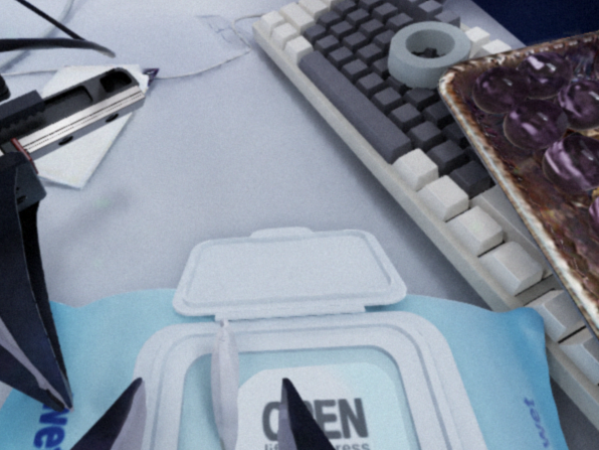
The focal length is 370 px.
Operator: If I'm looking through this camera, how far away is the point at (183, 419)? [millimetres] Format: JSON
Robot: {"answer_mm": 126}
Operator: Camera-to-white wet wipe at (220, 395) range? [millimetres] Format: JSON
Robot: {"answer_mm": 109}
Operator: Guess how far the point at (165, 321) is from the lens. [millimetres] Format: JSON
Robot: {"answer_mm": 148}
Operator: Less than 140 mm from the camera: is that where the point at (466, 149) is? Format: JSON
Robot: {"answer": false}
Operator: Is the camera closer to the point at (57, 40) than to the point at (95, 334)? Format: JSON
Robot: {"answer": true}
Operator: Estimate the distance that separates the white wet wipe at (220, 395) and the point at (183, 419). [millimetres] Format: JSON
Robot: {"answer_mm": 29}
